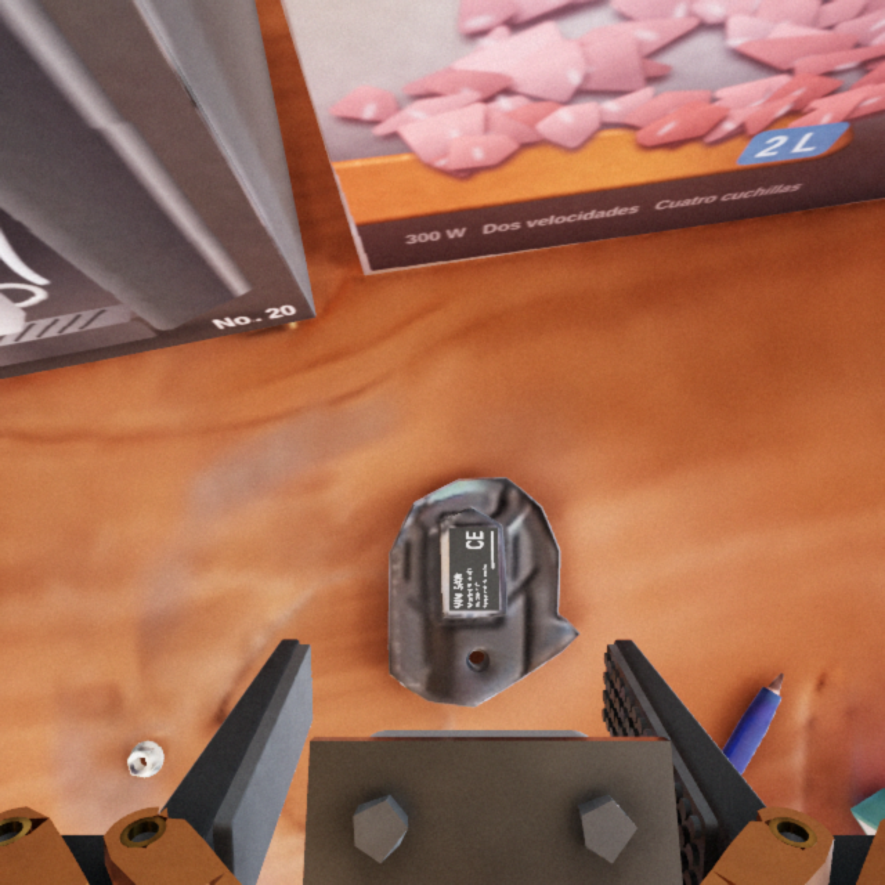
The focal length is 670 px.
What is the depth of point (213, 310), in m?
0.250
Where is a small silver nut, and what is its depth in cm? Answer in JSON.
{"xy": [147, 747], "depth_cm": 25.3}
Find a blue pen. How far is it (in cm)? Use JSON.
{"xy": [751, 733], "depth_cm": 24.8}
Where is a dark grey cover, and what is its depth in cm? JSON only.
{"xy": [447, 570], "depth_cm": 24.4}
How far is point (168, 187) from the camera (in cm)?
17.1
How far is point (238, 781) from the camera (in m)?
0.113
